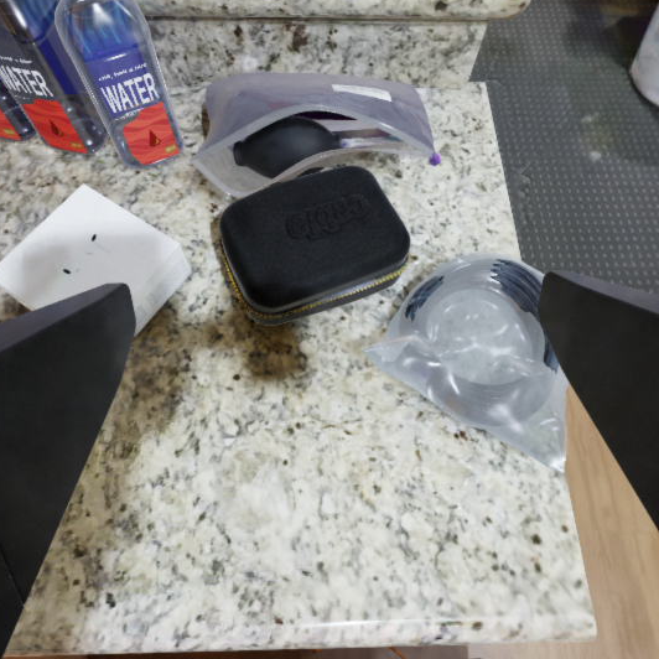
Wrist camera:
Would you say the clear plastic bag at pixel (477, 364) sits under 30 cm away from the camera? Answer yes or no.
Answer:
no
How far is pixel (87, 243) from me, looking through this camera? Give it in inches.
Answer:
14.9 in
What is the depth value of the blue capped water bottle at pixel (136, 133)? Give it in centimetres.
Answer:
41.5 cm
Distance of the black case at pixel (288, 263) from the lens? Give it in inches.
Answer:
14.3 in
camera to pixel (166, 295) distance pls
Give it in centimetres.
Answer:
40.9 cm
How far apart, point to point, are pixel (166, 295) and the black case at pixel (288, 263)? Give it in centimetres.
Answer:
11.2 cm
